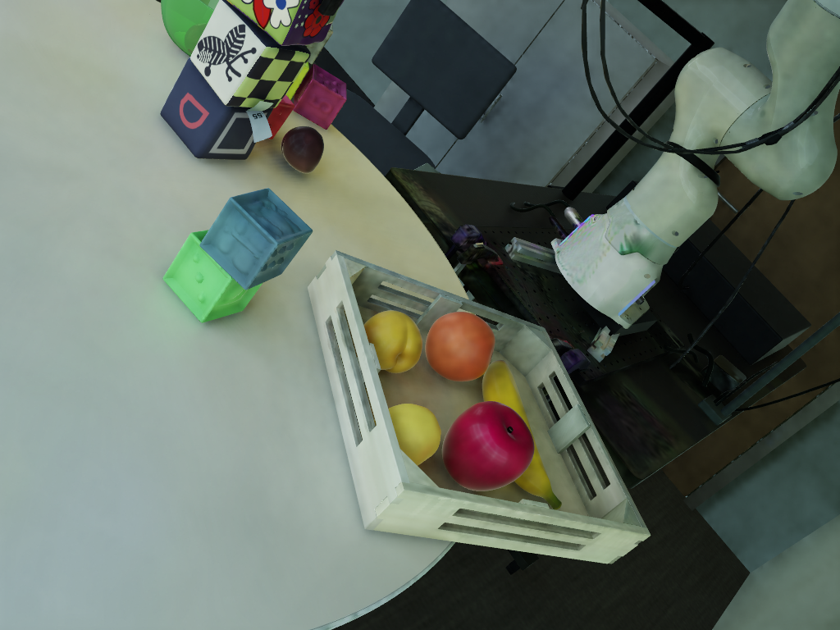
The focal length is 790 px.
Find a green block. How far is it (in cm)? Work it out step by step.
Position in the image: (197, 280)
Edges: (179, 251), (240, 311)
Size in the image = sqrt((240 - 179)^2 + (311 - 251)^2) = 86 px
Physical size: about 7.8 cm
Distance from the camera = focal length * physical size / size in the image = 790 * 7.8 / 86 = 71.7 cm
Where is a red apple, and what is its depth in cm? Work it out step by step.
Position in the image: (468, 444)
Edges: (454, 480), (519, 415)
Size in the image = sqrt((519 - 454)^2 + (480 - 415)^2) = 92 px
Physical size: about 8.2 cm
Distance from the camera = focal length * physical size / size in the image = 790 * 8.2 / 92 = 70.4 cm
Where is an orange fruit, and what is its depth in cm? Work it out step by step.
Position in the image: (467, 353)
Edges: (448, 379), (470, 313)
Size in the image = sqrt((470 - 448)^2 + (379 - 313)^2) = 70 px
Physical size: about 7.1 cm
Distance from the camera = focal length * physical size / size in the image = 790 * 7.1 / 70 = 80.1 cm
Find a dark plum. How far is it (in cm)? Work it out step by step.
Position in the image: (305, 141)
Edges: (292, 167), (312, 128)
Size in the image = sqrt((312 - 292)^2 + (167 - 128)^2) = 44 px
Physical size: about 5.2 cm
Distance from the camera = focal length * physical size / size in the image = 790 * 5.2 / 44 = 93.4 cm
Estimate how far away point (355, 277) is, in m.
0.790
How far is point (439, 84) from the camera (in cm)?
252.0
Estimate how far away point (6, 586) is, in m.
0.426
